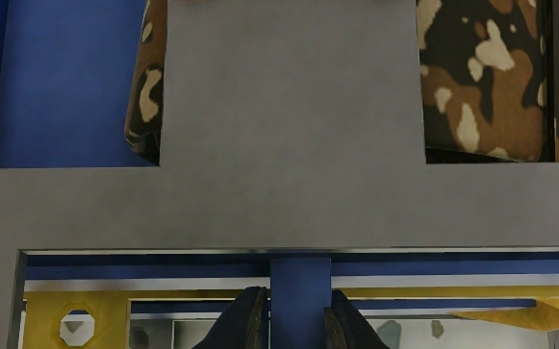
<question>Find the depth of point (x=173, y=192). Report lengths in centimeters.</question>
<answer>11.2 cm</answer>
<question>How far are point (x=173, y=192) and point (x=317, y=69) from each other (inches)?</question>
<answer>1.3 in</answer>
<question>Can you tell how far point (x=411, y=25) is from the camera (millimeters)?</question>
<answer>119 mm</answer>
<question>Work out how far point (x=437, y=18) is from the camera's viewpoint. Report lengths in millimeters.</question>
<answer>131 mm</answer>
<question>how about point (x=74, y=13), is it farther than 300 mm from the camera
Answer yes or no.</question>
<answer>no</answer>
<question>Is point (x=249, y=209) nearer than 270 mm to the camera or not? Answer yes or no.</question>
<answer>yes</answer>
